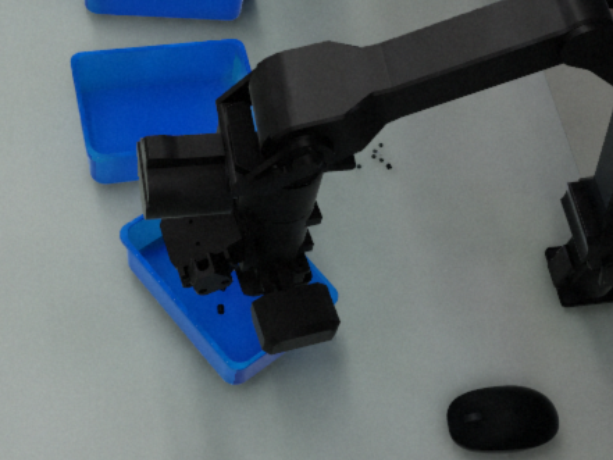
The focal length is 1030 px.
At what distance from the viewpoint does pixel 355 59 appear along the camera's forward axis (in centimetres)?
66.4

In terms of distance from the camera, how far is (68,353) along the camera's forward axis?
0.90 meters

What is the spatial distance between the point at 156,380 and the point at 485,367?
305 mm

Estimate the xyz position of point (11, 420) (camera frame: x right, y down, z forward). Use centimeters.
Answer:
(-24.8, 16.0, 85.8)

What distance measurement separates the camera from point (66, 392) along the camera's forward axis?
0.88 metres

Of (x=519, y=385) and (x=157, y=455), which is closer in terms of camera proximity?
(x=157, y=455)

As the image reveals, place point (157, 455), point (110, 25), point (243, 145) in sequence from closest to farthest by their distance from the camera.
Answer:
1. point (243, 145)
2. point (157, 455)
3. point (110, 25)

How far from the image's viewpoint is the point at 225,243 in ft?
2.53

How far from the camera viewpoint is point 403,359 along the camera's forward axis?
946 millimetres

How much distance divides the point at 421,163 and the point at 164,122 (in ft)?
0.86

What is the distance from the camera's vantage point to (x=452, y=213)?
40.78 inches

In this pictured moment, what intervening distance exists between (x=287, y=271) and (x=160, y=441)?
0.641ft

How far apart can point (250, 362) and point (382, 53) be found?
312mm

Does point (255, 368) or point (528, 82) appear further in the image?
point (528, 82)

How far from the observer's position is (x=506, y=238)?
3.384 ft

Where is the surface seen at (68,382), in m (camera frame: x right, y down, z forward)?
(-0.205, 0.132, 0.883)

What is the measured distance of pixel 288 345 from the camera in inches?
30.83
